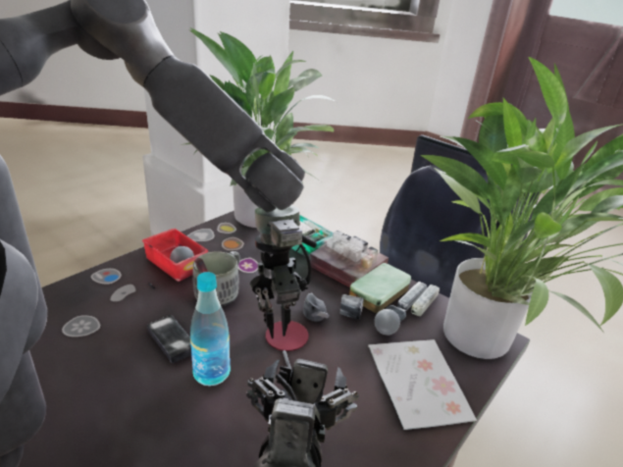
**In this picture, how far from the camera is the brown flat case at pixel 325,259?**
Roughly 47.1 inches.

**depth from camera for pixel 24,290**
Roughly 13.0 inches.

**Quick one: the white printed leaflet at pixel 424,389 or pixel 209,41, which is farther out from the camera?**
Pixel 209,41.

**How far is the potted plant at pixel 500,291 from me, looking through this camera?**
Roughly 36.5 inches.

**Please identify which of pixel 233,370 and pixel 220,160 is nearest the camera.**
Pixel 220,160.

